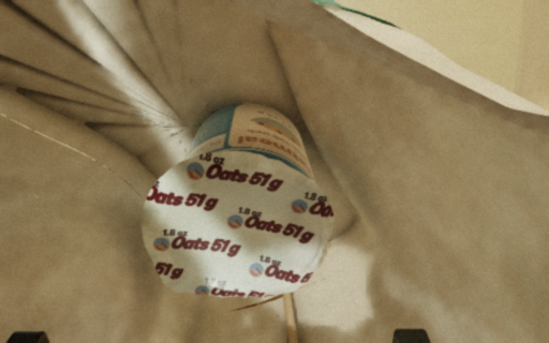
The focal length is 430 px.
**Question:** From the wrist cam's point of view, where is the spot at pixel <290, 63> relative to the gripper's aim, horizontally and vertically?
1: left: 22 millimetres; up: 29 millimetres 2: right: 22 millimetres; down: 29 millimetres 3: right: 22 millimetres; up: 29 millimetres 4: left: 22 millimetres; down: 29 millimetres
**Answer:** 3

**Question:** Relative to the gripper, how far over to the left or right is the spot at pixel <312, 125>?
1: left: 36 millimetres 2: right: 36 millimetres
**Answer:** 2

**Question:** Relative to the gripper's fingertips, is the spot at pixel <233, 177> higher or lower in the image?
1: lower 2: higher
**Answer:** 2

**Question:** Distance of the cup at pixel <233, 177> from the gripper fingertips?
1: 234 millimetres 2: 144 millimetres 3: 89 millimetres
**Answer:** 3

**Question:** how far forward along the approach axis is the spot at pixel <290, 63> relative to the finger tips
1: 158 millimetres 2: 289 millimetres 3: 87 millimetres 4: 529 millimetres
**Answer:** 1

